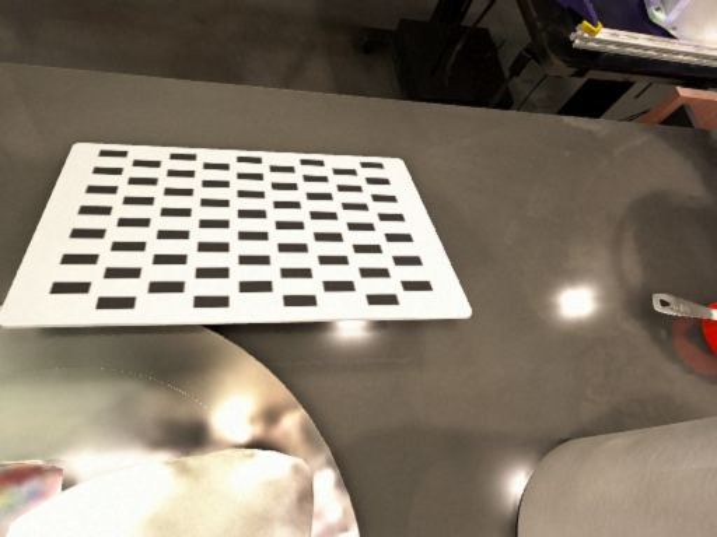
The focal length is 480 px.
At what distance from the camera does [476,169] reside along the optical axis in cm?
52.7

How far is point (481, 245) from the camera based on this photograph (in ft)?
1.595

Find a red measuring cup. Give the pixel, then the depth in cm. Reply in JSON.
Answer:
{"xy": [710, 313], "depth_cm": 48.2}

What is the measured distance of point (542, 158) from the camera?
1.841ft

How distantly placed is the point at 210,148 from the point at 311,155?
95mm

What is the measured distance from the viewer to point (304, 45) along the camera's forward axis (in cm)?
181.6

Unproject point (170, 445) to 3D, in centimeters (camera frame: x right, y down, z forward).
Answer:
(-13.2, 12.4, 33.8)

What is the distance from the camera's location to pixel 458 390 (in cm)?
41.5

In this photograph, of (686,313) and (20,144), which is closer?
(20,144)

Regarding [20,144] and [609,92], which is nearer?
[20,144]

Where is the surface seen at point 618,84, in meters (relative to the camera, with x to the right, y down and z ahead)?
(0.558, -0.395, 1.037)

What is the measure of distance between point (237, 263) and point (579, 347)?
331 millimetres

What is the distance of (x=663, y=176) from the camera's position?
23.75 inches

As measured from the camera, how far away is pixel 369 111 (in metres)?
0.522

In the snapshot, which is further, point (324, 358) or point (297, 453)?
point (324, 358)

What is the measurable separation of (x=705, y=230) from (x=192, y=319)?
595 millimetres

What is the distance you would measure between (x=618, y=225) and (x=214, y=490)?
1.615 ft

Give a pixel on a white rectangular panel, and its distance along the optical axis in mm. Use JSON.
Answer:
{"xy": [154, 202], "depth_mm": 384}

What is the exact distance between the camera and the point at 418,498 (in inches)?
14.58
